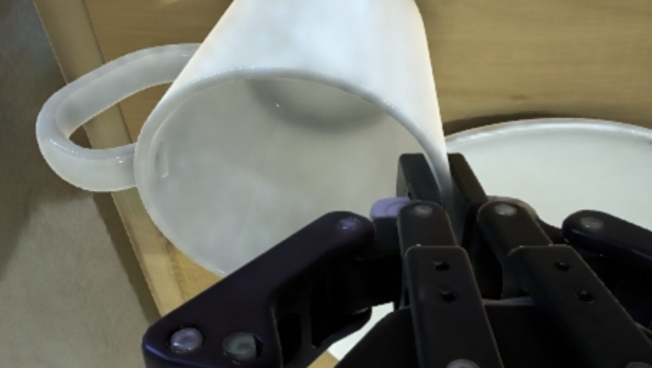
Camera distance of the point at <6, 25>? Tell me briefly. 36.8 centimetres.
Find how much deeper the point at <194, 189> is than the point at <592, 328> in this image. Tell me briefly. It's 10.7 centimetres farther away.
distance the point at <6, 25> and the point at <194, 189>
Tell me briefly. Roughly 26.8 centimetres in a straight line.
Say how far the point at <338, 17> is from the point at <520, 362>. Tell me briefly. Roughly 10.5 centimetres.
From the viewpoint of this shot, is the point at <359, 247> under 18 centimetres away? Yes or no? yes
